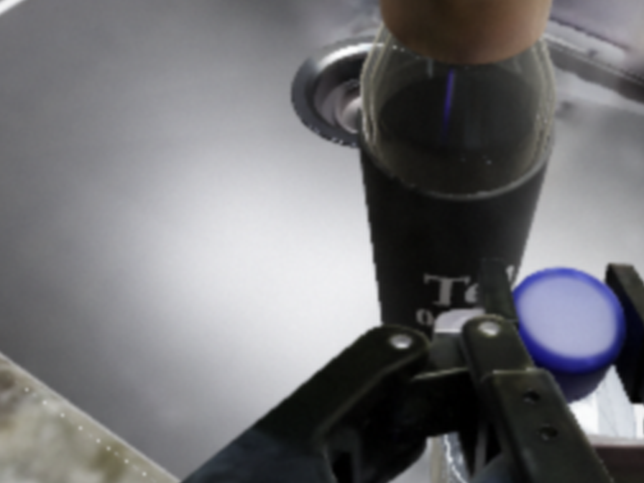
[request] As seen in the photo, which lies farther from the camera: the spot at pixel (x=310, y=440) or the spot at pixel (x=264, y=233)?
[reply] spot at pixel (x=264, y=233)
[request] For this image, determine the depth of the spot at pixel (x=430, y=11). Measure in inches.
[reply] 5.7
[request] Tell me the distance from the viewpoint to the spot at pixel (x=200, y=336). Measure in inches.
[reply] 14.1
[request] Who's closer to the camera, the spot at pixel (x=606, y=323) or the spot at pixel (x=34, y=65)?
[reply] spot at pixel (x=606, y=323)
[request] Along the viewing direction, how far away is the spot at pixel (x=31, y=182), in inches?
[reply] 17.3
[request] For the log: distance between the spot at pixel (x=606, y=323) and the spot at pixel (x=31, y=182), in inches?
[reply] 15.5
